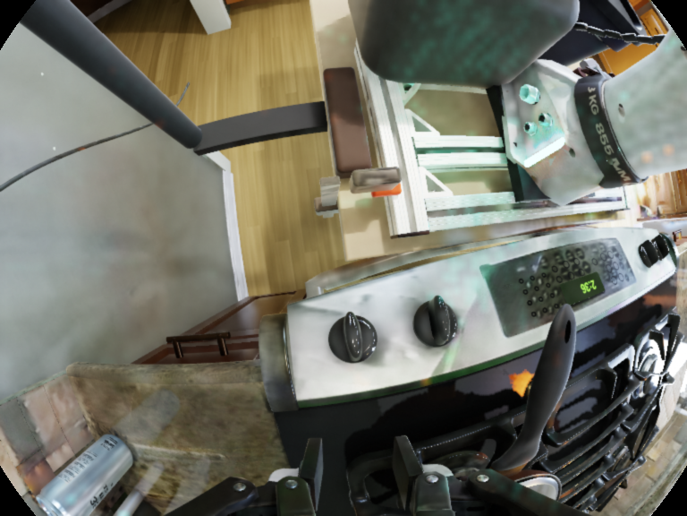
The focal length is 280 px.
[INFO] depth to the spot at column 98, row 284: 330 mm.
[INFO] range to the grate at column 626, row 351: 228 mm.
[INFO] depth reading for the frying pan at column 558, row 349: 133 mm.
